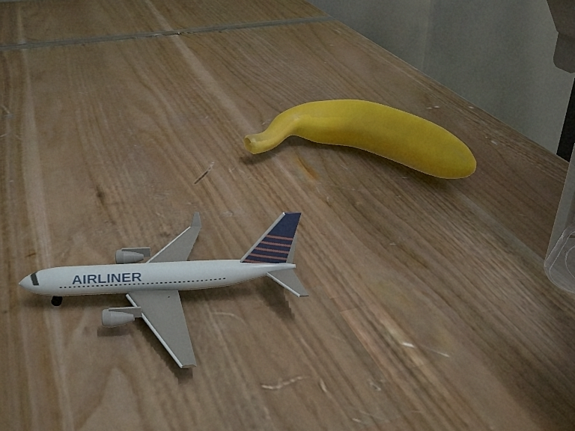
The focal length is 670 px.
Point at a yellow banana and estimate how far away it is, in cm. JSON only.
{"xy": [428, 155], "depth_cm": 48.0}
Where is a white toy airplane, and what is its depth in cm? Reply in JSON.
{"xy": [150, 278], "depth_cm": 35.7}
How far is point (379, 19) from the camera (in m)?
1.15
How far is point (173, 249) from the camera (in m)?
0.40
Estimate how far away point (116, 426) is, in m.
0.30
